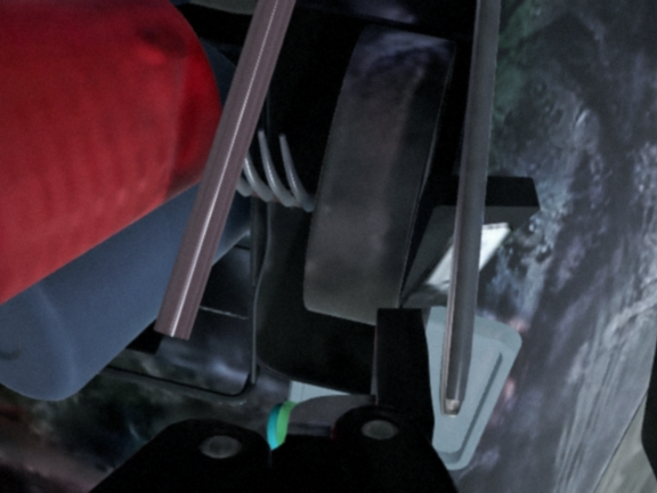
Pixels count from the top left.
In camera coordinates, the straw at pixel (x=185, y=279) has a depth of 258 mm.
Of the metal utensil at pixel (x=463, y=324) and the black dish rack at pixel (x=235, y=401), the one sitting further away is the black dish rack.
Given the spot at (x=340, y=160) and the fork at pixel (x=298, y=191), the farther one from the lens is the fork at pixel (x=298, y=191).
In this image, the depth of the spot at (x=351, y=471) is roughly 116 mm.
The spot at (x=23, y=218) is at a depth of 233 mm.
